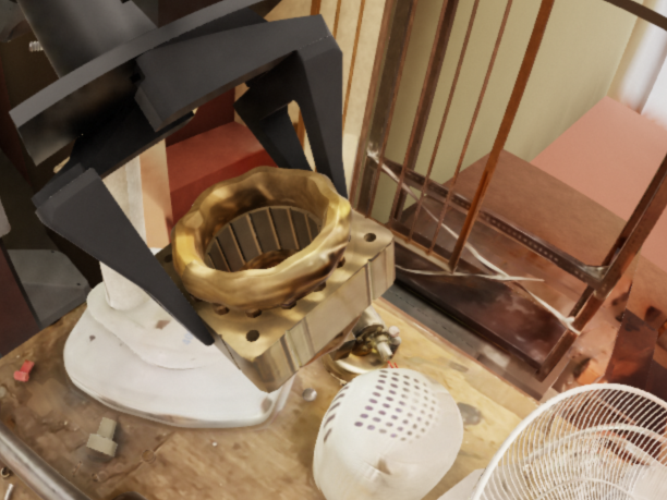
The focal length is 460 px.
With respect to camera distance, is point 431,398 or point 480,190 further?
point 480,190

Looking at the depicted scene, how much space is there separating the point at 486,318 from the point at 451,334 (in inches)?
5.46

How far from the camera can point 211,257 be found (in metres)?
0.17

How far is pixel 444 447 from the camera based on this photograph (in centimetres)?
29.8

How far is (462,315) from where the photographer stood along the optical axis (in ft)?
5.01

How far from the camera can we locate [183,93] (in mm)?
129

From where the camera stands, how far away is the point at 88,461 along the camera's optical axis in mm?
375

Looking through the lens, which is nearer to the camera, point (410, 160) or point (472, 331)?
point (472, 331)

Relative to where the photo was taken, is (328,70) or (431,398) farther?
(431,398)

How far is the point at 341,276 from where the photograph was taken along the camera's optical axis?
155 mm

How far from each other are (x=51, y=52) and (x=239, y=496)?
1.279 ft

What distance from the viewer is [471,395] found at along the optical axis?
497 mm

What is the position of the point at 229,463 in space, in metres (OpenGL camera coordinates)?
(-0.103, -0.205, -0.401)

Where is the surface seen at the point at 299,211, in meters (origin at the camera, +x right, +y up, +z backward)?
(-0.014, 0.015, -0.182)

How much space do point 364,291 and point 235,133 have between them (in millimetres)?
1710

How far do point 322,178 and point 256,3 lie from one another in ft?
0.23

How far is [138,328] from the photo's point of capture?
44.9 centimetres
